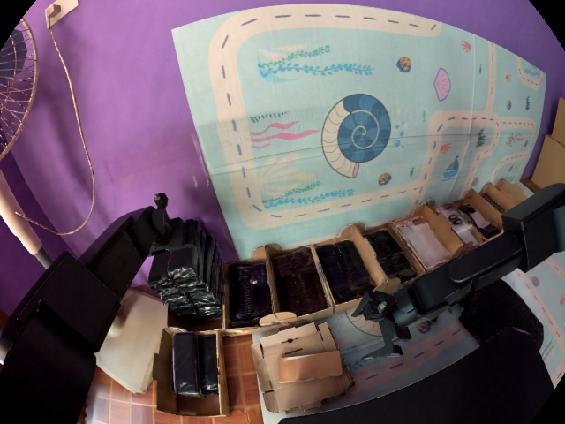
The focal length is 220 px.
(1) From where this photo was taken, how far away is the black parcel at [210, 360] in m?
Solution: 0.516 m
(2) Of point [234, 285] and point [354, 103], which sits deeper in the scene?
Solution: point [234, 285]
(3) What is the distance between point [372, 110] and the black parcel at [210, 360], measured point to point in m?
Solution: 0.821 m
(4) Which is the more distant of point [272, 293] and point [273, 366]?
Solution: point [272, 293]
(5) how far away is point [372, 110] from the camera in this shot
I need it in m.
Solution: 0.522 m
(6) distance the flattened cardboard box at [305, 341] and point [234, 285]
I need it in m.
Solution: 0.313 m
